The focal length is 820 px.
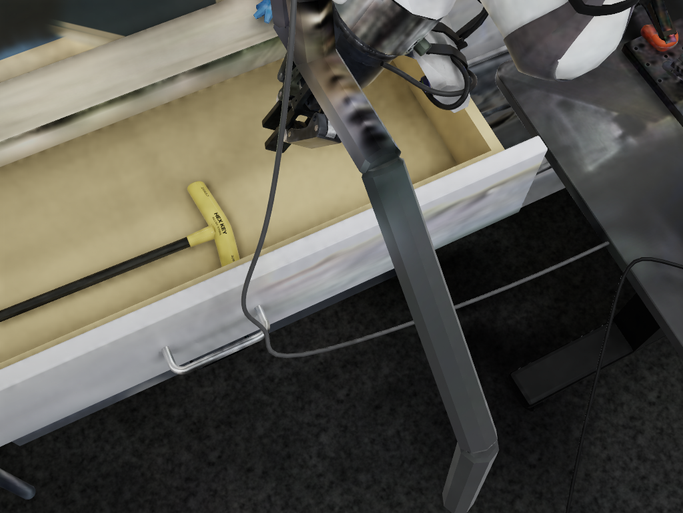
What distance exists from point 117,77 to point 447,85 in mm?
333

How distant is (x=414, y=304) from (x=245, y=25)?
405 mm

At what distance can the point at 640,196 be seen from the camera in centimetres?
89.5

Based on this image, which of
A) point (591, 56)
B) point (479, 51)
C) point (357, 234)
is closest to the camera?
point (591, 56)

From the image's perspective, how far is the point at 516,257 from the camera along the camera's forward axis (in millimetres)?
1684

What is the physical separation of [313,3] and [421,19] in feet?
0.493

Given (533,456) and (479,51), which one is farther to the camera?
(533,456)

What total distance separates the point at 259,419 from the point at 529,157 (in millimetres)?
896

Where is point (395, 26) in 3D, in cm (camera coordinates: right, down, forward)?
(4.3, -18.3, 65.1)

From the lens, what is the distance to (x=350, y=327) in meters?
1.624

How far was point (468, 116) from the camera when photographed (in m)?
0.876

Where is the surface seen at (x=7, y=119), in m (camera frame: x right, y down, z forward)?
(-0.323, -0.132, 0.789)

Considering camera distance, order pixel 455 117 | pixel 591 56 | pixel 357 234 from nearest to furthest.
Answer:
pixel 591 56
pixel 357 234
pixel 455 117

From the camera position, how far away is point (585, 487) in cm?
149.8

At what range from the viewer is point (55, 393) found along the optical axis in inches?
31.31

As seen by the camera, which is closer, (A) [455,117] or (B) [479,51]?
(A) [455,117]

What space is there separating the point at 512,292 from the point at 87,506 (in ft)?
2.987

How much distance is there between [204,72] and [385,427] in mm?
906

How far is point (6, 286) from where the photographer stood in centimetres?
89.5

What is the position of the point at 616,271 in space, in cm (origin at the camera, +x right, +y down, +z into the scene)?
(56.3, 3.1, 167.1)

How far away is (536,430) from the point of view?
60.66 inches

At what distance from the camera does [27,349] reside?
866 mm

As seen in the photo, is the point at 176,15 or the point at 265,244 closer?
the point at 176,15
